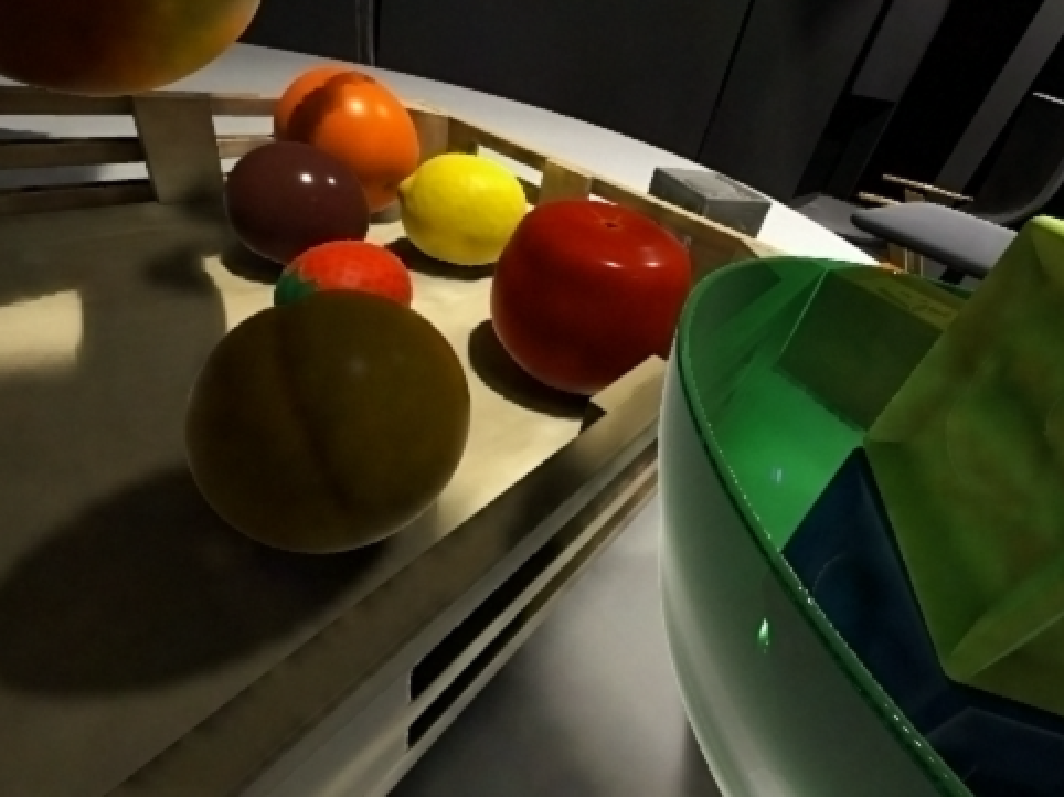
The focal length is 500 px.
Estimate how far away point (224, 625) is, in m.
0.104
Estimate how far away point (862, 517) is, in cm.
10.8
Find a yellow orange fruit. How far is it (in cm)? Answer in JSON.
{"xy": [354, 378], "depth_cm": 9.5}
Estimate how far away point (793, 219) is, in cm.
50.5
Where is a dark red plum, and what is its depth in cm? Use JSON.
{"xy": [285, 177], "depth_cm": 19.2}
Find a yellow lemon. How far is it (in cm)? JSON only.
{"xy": [477, 195], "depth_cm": 22.7}
